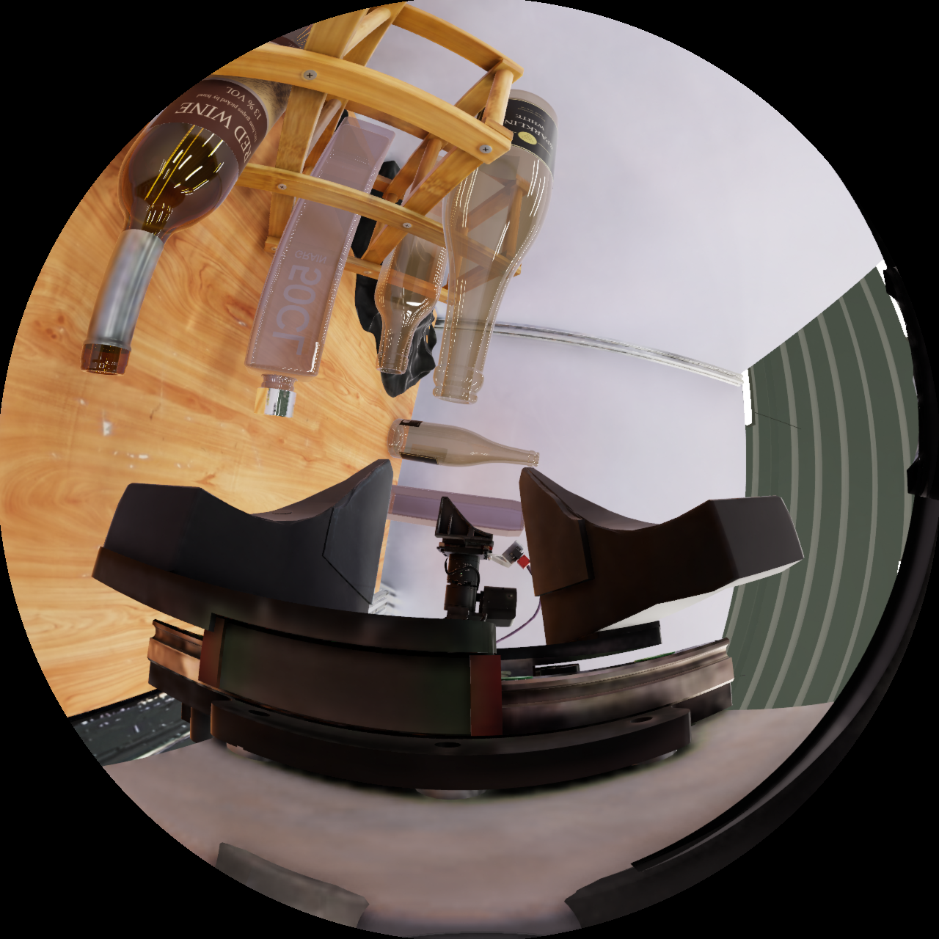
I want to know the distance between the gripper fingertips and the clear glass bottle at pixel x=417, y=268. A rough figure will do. 0.21 metres
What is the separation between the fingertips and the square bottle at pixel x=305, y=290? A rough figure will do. 0.19 metres
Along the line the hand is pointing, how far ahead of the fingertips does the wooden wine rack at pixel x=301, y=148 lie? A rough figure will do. 0.15 metres
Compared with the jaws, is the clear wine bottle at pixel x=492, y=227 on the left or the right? right
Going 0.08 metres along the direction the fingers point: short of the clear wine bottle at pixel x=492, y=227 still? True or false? true
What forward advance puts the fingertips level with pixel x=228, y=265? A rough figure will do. 0.18 metres
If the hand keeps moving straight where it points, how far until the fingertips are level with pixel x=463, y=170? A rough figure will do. 0.15 metres
